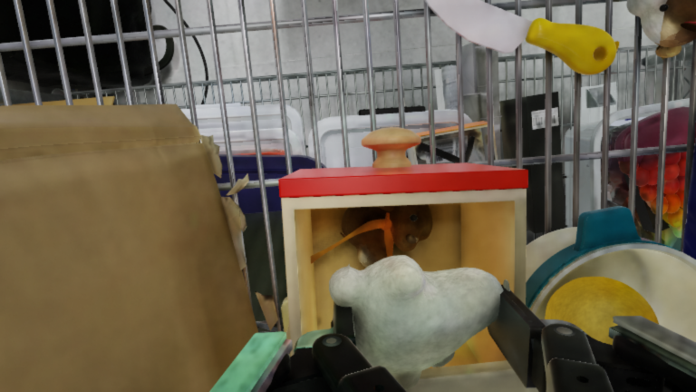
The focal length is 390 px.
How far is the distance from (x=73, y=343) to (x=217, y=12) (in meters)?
0.953

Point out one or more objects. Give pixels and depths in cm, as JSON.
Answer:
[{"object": "white plush toy", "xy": [441, 307], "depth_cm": 14.2}]

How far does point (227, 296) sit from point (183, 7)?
905 millimetres

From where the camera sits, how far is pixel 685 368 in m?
0.096

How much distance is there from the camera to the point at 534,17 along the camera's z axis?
3.137ft

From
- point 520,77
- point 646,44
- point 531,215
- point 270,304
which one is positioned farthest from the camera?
point 646,44

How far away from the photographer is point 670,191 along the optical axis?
27.52 inches

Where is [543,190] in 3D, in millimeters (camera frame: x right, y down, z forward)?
(371, -11, 748)

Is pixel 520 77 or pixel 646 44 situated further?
pixel 646 44

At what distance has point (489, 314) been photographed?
0.148 m

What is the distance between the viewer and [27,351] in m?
0.133

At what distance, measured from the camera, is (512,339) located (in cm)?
13.8

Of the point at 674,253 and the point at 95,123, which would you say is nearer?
the point at 95,123

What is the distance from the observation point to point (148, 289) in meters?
0.192

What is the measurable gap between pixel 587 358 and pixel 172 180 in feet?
0.683

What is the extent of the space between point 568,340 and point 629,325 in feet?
0.057

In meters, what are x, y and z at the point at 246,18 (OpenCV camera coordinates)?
(-0.242, -0.424, 0.943)

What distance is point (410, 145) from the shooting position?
21.1 cm
